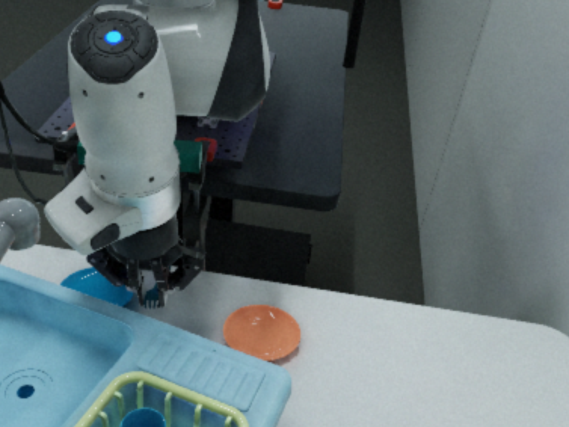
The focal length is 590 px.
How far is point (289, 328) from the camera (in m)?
0.76
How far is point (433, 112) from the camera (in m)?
2.21
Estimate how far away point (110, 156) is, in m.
0.49
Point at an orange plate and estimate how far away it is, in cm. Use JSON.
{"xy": [267, 322], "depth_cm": 77.0}
